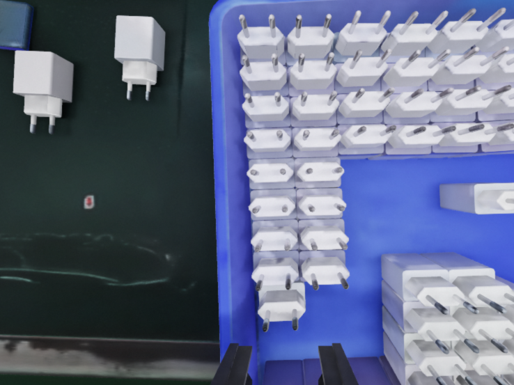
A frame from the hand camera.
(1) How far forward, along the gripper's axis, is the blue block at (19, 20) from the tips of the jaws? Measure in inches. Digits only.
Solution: 4.5
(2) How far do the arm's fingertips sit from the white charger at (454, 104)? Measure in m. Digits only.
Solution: 0.202
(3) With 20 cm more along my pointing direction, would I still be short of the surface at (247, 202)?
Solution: no
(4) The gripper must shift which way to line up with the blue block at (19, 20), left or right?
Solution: left
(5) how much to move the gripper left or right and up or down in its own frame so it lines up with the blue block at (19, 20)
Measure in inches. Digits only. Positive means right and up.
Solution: [-11.2, 10.7]
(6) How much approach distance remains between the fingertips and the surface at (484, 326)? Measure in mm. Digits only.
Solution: 42
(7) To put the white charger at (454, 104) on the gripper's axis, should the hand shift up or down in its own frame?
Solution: up
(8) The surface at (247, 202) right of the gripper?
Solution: no
